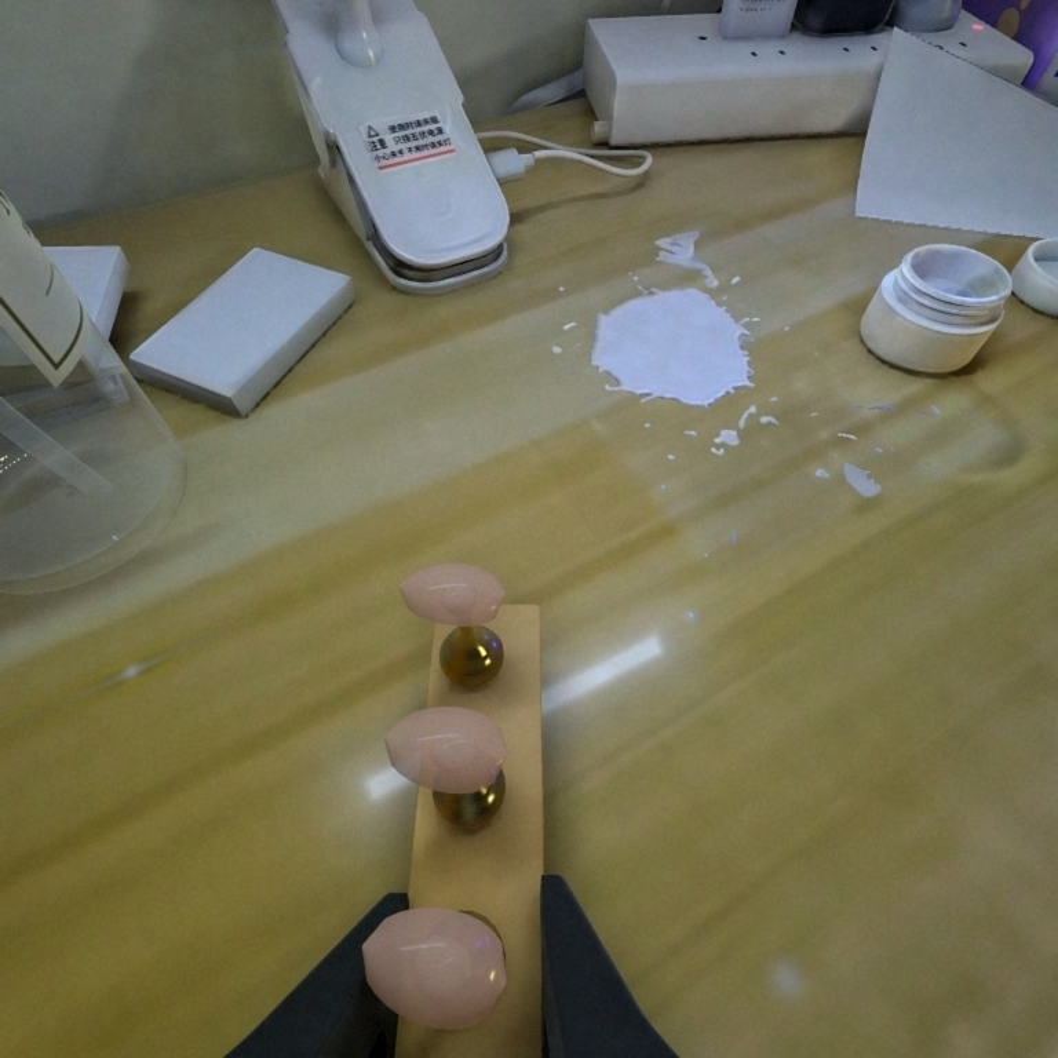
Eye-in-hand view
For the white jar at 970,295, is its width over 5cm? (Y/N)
N
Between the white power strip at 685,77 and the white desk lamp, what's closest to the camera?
white desk lamp
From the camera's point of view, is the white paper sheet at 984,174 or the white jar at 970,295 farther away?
white paper sheet
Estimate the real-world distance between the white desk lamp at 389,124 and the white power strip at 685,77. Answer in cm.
13.4
